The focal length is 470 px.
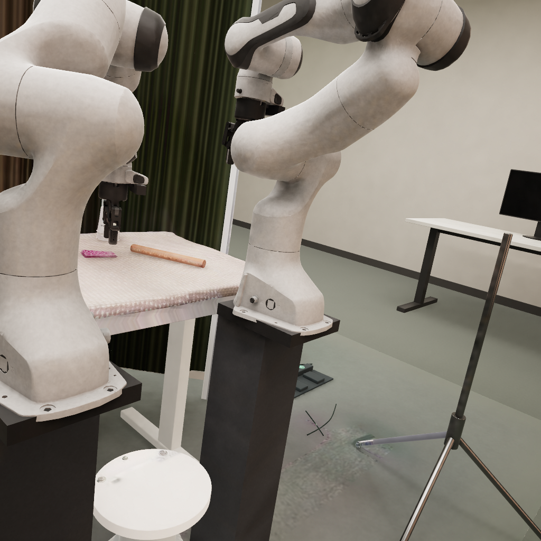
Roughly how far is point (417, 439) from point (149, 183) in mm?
1305

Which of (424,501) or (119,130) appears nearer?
(119,130)

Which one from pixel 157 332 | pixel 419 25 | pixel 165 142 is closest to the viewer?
pixel 419 25

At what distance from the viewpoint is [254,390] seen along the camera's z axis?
98.4 centimetres

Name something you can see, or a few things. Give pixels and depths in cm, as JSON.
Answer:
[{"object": "tripod stand", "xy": [454, 436], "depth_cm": 136.7}, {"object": "brown stick", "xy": [185, 258], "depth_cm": 136.7}]

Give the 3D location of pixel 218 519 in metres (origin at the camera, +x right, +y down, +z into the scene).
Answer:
(-0.119, 0.577, 1.097)

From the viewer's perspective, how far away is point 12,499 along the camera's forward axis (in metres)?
0.618

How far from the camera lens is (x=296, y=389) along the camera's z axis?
7.333 feet

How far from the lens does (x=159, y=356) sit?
6.396 feet

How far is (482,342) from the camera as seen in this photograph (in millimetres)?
1305

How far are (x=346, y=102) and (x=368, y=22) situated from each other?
0.119 m

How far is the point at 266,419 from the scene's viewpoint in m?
1.033

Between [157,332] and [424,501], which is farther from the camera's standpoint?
[157,332]

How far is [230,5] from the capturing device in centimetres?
168.4

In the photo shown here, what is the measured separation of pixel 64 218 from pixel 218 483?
0.759 meters

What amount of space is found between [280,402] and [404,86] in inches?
27.32

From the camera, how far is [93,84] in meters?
0.546

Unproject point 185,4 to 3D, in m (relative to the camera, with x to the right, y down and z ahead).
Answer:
(-0.296, -0.924, 1.642)
